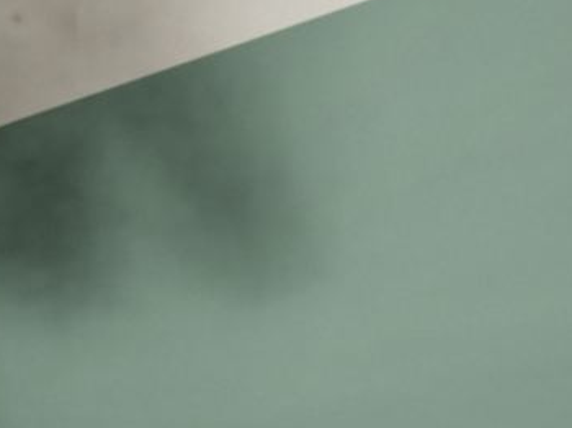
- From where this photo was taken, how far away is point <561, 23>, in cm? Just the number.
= 11.6
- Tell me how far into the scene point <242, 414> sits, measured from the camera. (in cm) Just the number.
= 14.2
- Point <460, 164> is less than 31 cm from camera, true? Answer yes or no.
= yes
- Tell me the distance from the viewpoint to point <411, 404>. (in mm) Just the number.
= 142
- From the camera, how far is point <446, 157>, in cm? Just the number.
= 12.4
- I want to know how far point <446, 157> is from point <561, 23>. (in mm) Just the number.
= 26
